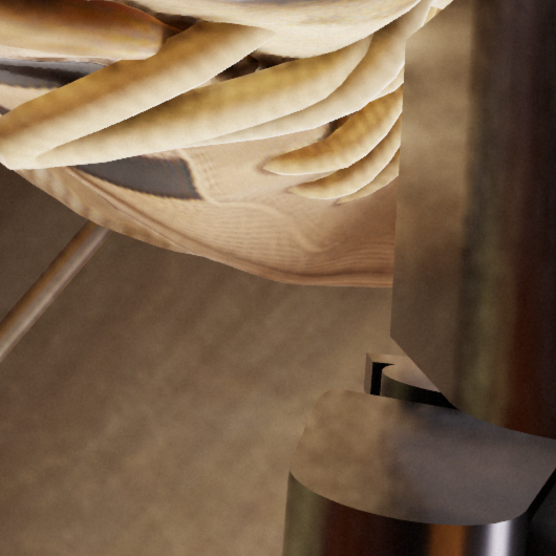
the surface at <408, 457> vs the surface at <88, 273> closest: The surface at <408, 457>.
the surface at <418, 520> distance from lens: 0.044 metres.
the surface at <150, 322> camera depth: 0.308 metres.
